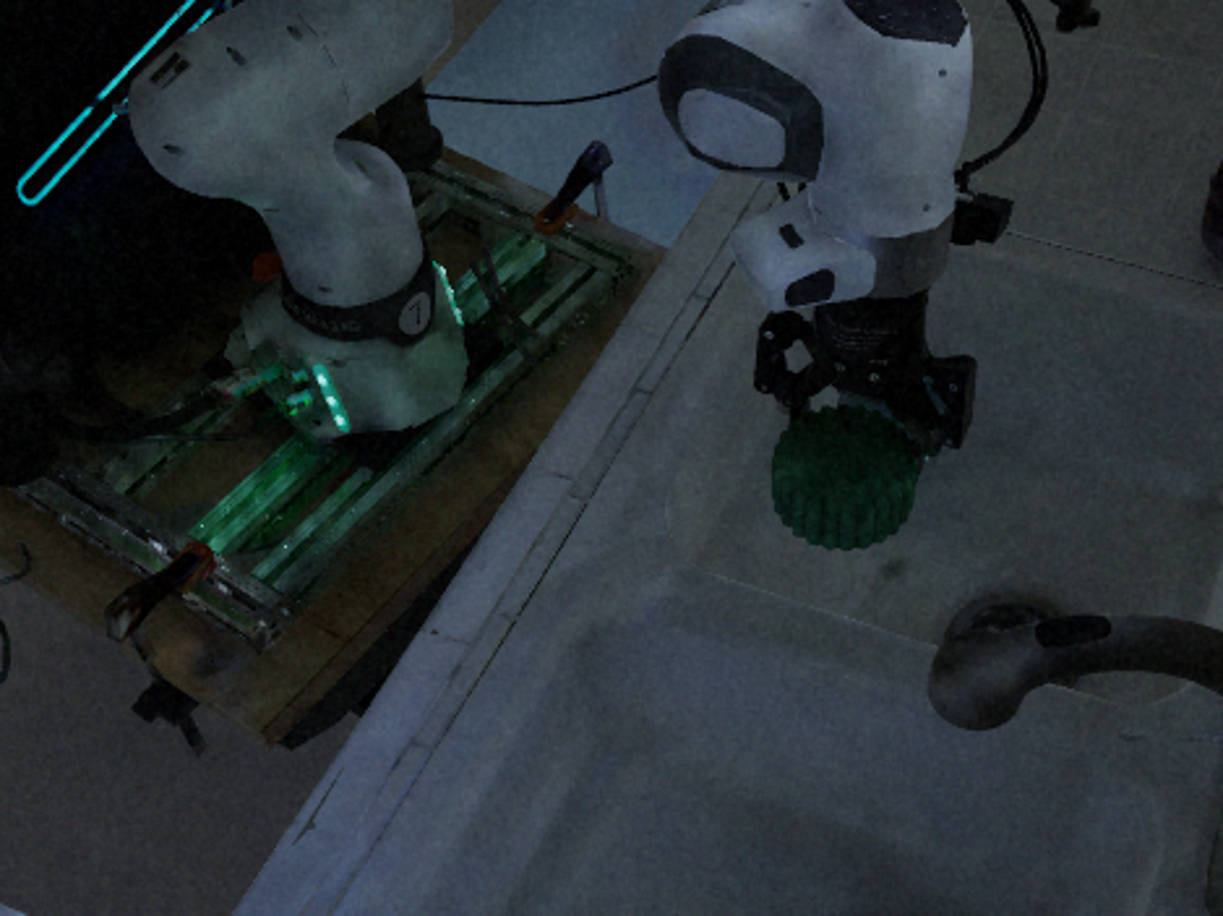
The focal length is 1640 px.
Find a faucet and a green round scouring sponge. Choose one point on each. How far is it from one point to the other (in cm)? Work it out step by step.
Faucet: pixel (1036, 653), depth ≈ 86.2 cm
Green round scouring sponge: pixel (840, 447), depth ≈ 108.8 cm
Gap across the image ≈ 14.1 cm
Depth gap = 108.8 - 86.2 = 22.6 cm
Total distance = √(gap across the image² + depth gap²) = √(14.1² + 22.6²) = 26.6 cm
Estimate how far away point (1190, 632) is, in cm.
89.0
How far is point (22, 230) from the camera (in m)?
1.34
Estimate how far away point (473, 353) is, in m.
1.45
